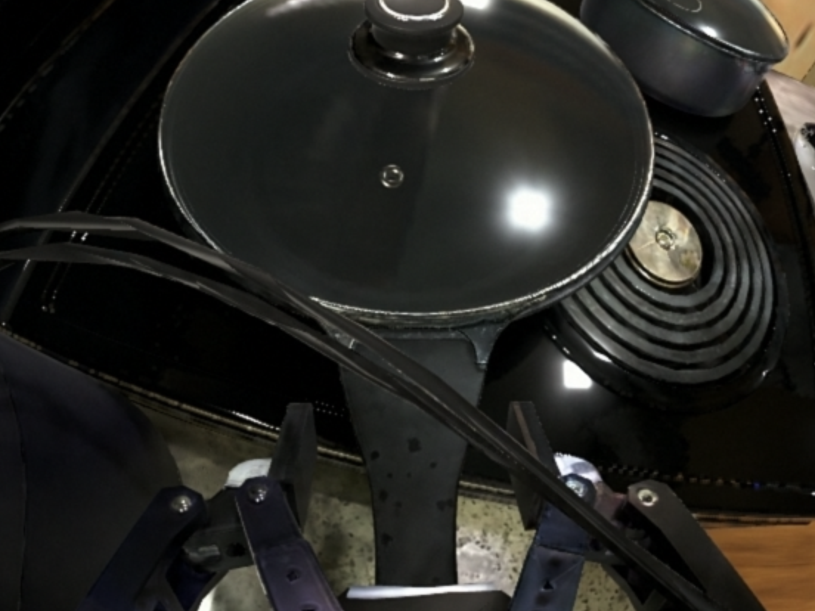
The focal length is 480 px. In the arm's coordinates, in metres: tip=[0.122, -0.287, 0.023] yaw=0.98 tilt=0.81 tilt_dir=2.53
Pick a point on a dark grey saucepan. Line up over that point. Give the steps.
Dark grey saucepan: pixel (642, 36)
Spot straight below the gripper: (410, 421)
Gap right in the image ≈ 0.187 m
Gap up in the image ≈ 0.275 m
Image right, in the arm's axes = (cos(yaw), sin(yaw)) = (cos(0.98), sin(0.98)) = (0.557, 0.830)
Image up, in the arm's axes = (-sin(yaw), cos(yaw)) = (-0.830, 0.557)
Move = gap right × image right + gap up × image up = 0.187 × (0.557, 0.830) + 0.275 × (-0.830, 0.557) = (-0.124, 0.308) m
Goal = tip + move = (0.122, -0.287) + (-0.124, 0.308) = (-0.002, 0.021) m
Distance to move = √((-0.124)² + 0.308²) = 0.332 m
Lined up before moving (within 0.02 m)? 0.332 ≥ 0.02, so no
